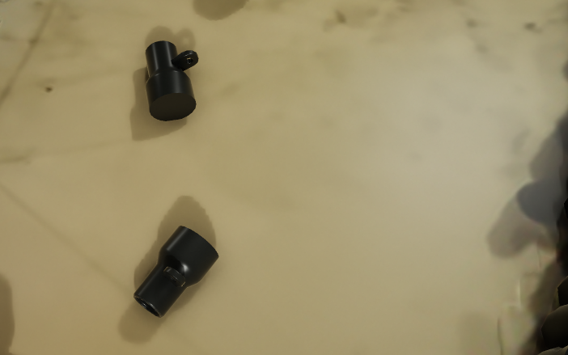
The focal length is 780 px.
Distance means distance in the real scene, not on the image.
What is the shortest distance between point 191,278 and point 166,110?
10.3 centimetres

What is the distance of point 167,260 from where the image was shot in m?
0.382

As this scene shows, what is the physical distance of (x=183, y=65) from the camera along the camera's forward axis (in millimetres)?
441

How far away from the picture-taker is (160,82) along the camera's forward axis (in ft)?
1.399

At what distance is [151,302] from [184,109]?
11.8 cm

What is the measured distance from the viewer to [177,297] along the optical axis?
15.11 inches

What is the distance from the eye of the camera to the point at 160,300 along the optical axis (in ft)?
1.233

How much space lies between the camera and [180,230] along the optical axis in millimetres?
390

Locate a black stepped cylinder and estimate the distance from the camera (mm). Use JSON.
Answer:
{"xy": [162, 69], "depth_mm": 433}

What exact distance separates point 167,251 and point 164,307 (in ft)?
0.090

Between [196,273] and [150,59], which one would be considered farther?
[150,59]

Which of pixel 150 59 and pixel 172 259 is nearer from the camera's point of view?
pixel 172 259

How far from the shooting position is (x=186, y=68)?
1.456 feet

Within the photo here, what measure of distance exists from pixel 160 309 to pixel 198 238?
0.127 feet

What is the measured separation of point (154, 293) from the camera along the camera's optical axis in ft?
1.232

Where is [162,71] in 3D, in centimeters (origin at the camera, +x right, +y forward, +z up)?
(-6.7, 43.0, 5.9)

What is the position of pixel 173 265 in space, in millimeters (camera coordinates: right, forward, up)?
(-54, 380, -43)
